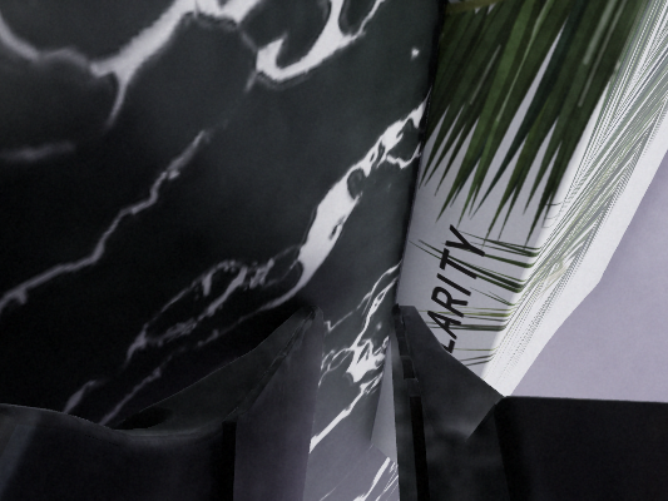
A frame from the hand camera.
Estimate the real-world distance between point (276,29) and point (162,237).
=> 3.8 cm.
Relative to point (65,29), how far back does point (270,428) sit?
=> 2.8 cm.
depth from camera for point (276,29)
=> 9.0 cm.
Could you figure out which of point (162,237) and point (628,185) is farther away?
=> Point (628,185).
